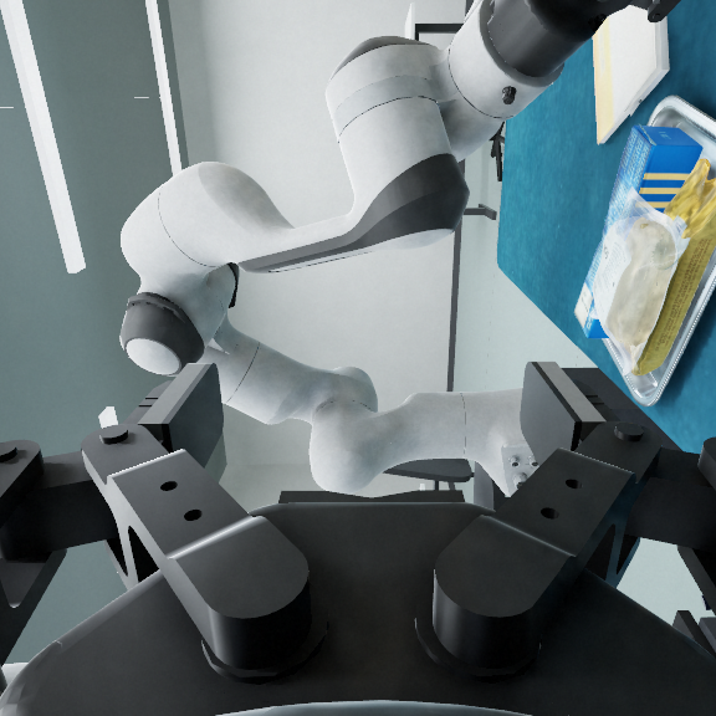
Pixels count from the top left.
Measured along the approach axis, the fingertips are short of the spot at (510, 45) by thirty-three centimetres.
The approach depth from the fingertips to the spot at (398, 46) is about thirty-eight centimetres.
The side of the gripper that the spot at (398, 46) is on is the right.
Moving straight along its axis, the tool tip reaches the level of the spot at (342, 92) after thirty-seven centimetres.
